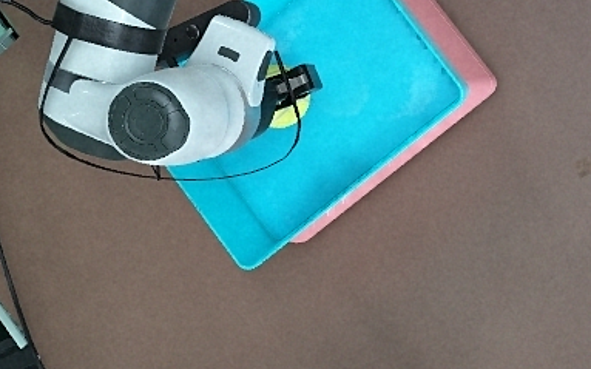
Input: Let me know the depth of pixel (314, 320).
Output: 190cm
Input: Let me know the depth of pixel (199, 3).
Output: 190cm
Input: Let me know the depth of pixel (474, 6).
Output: 180cm
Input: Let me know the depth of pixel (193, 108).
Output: 132cm
